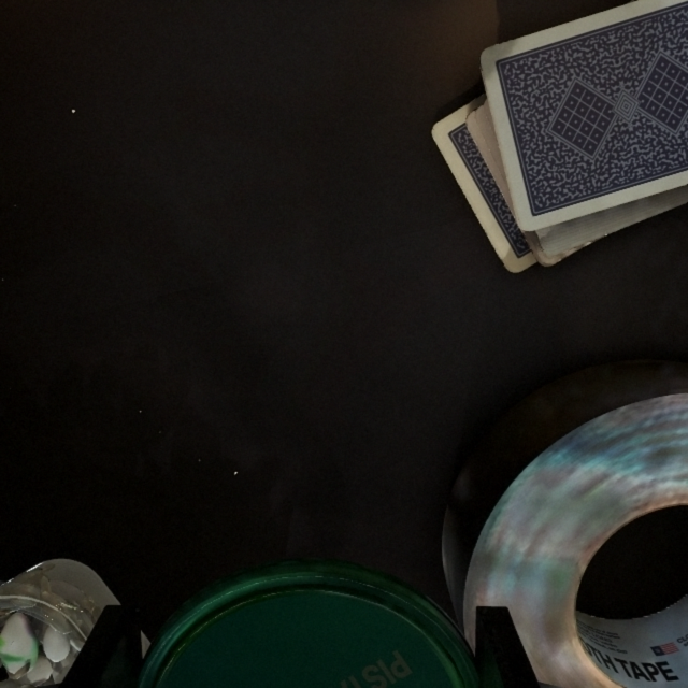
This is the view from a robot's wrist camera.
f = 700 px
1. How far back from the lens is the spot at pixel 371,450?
Depth: 28.2 centimeters.
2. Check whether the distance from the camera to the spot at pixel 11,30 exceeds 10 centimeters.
Yes
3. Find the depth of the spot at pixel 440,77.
It's 25.3 centimeters away.
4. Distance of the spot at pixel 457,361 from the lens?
Roughly 27.5 centimeters.
